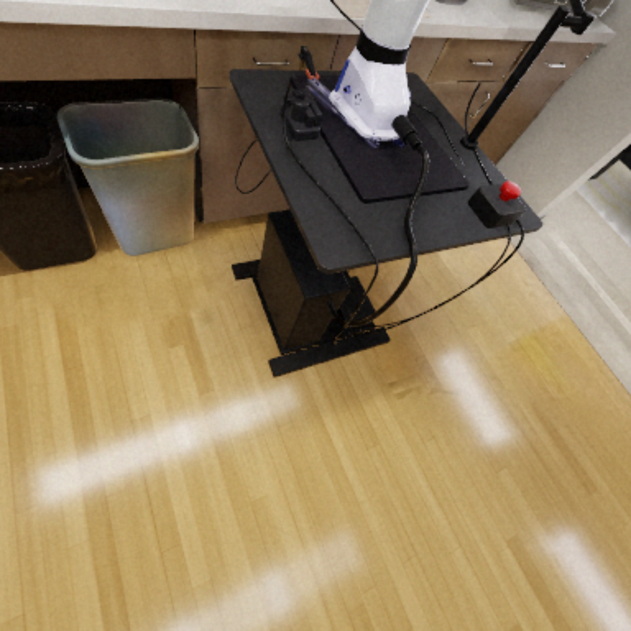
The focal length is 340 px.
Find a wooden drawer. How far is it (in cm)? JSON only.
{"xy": [497, 58], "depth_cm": 133.7}
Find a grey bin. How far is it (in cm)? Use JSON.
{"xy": [151, 133], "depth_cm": 125.0}
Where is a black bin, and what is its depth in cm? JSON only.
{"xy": [30, 216], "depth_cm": 109.7}
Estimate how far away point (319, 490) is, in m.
1.173
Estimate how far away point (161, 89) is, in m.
1.323
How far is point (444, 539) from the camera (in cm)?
118.4
